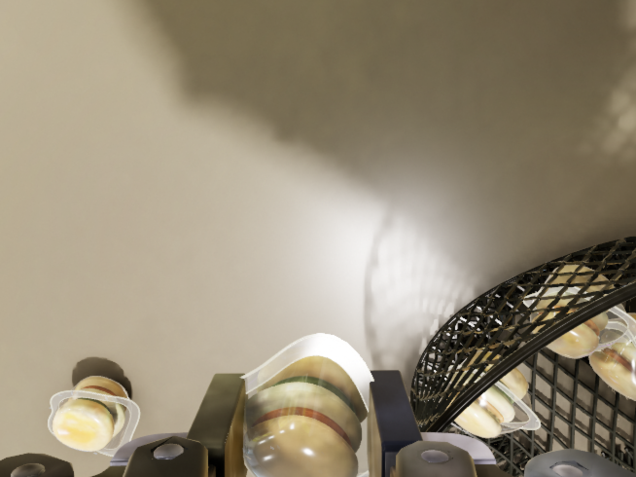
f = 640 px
Query: Where is the black wire mesh basket seen at (425,422) left-right relative to the gripper fingers, and how far?
Result: I'd say 3.4cm right.
Query: Homework: in the wrist camera image, how far above or below the gripper axis is the black wire mesh basket seen at (425,422)?
Result: Move 2.2cm down.
Query: Going 3cm along the direction the fingers point: short of the black wire mesh basket seen at (425,422) still? True or false?
Result: True
